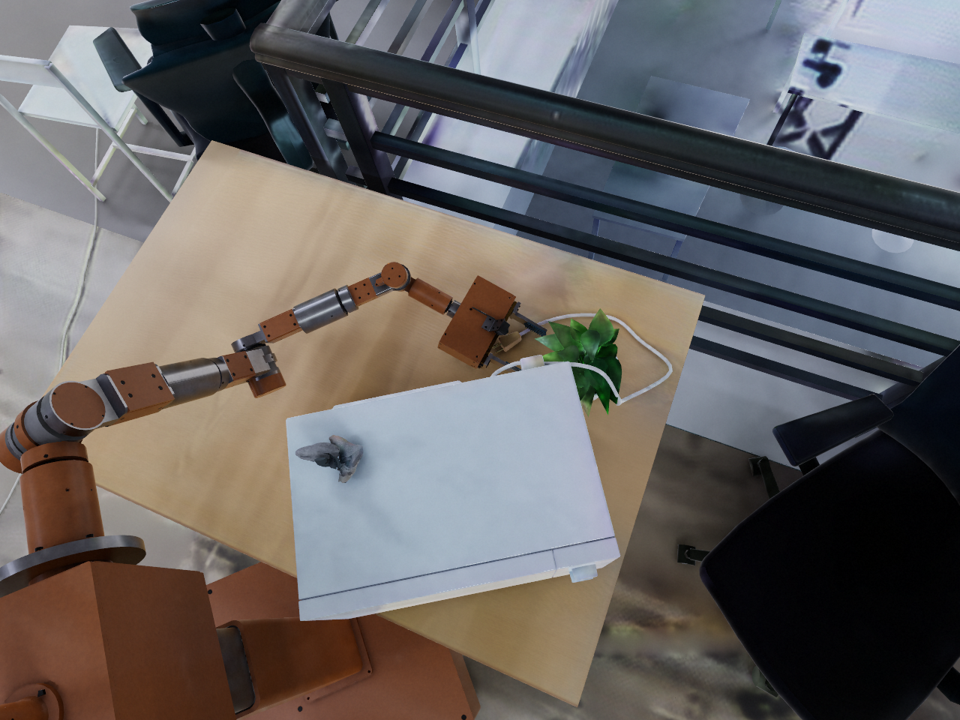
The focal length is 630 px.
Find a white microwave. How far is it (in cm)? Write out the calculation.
Pixel: (463, 458)
Edges: (292, 511), (596, 462)
Size in the image = √((596 − 292)² + (511 − 462)²) = 308 px
True size ≈ 46.0 cm
Depth = focal length × true size / size in the image = 630 × 46.0 / 308 = 94.1 cm
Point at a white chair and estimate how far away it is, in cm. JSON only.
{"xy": [60, 86], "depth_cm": 185.1}
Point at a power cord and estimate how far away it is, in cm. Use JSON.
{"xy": [622, 400], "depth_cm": 116.2}
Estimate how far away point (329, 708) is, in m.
1.55
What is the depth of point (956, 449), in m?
1.29
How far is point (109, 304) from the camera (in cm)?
142.2
